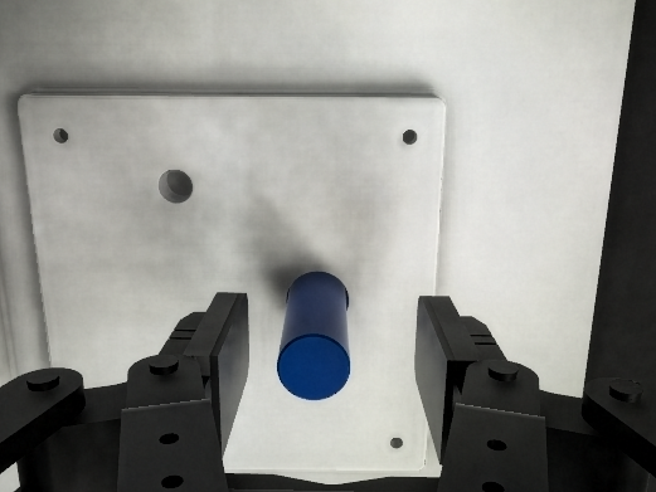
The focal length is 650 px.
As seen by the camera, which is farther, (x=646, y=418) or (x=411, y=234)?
(x=411, y=234)

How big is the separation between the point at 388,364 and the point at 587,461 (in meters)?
0.09

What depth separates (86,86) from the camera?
0.567 feet

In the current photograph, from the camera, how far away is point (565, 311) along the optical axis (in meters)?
0.19

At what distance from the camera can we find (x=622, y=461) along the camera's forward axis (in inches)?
4.00

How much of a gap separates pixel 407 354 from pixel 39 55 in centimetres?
12.8

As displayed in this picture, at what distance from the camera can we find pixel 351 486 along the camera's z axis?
0.08 meters

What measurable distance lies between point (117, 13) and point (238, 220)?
62 mm

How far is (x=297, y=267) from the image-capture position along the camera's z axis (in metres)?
0.18

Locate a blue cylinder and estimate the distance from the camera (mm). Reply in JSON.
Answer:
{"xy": [310, 307], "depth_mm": 154}

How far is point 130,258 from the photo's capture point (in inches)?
6.99

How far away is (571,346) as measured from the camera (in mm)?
194

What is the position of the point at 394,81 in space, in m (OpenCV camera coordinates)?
(0.018, -0.044, 0.172)

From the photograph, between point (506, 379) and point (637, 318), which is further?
point (637, 318)

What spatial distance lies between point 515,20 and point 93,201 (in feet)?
0.39

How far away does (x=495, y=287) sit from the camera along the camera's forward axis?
0.619ft

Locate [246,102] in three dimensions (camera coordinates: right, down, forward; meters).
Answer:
(-0.021, -0.037, 0.166)

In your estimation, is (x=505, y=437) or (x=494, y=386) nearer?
(x=505, y=437)
